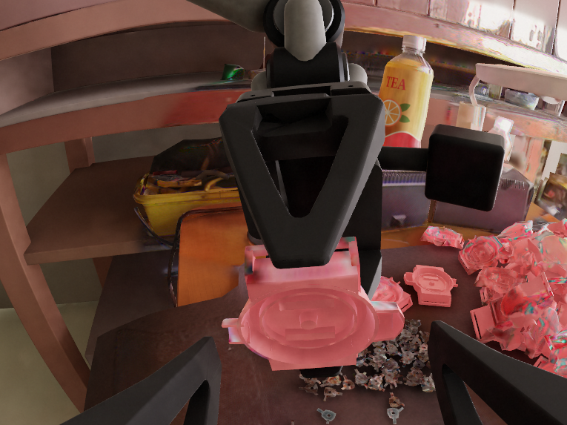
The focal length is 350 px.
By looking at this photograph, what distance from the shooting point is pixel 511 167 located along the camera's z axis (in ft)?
1.62

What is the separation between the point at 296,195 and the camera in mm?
192

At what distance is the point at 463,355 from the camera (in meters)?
0.07

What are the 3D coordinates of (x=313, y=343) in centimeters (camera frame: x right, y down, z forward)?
(1.0, 4.6, 11.9)

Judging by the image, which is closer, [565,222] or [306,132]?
[306,132]

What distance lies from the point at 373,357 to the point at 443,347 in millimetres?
183

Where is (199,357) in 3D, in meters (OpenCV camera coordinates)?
(-0.025, 0.041, 0.093)

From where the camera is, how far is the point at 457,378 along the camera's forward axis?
87 millimetres

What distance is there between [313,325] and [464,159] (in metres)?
0.12

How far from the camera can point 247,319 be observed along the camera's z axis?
11.2 cm

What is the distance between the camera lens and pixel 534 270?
0.916 ft

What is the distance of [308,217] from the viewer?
0.327ft

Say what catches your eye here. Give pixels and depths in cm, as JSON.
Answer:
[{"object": "white round disc", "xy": [557, 83], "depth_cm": 10.5}]

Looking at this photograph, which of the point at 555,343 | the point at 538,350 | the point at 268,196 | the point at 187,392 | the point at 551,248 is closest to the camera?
the point at 187,392

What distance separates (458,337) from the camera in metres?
0.08

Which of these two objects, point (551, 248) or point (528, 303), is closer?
point (528, 303)

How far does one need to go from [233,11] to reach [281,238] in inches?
9.69

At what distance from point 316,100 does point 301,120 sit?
11 mm
